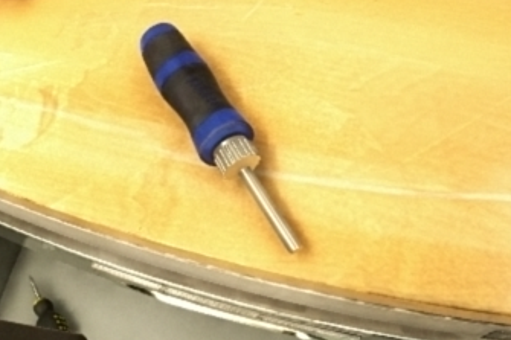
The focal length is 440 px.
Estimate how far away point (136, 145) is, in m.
0.257
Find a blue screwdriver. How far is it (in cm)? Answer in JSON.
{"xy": [234, 137], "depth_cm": 22.5}
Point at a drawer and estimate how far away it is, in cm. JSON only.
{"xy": [197, 301], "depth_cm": 27.4}
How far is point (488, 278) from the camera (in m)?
0.211
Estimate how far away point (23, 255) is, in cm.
42.9
